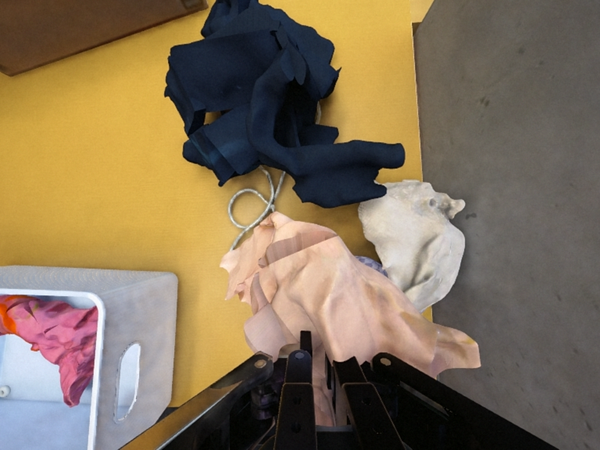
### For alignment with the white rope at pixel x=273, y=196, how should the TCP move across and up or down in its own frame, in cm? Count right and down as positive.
(-6.5, -14.3)

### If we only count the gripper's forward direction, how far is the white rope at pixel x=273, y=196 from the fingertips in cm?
24.5

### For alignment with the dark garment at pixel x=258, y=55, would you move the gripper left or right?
left

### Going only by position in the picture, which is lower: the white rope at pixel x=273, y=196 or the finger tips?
the finger tips

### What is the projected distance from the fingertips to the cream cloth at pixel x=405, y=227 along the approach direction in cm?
14.7

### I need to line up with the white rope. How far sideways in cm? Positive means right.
-6.5

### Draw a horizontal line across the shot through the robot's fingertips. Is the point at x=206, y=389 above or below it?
below

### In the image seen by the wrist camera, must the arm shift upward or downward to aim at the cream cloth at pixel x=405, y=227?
up

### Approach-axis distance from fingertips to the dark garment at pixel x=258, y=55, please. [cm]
7.9

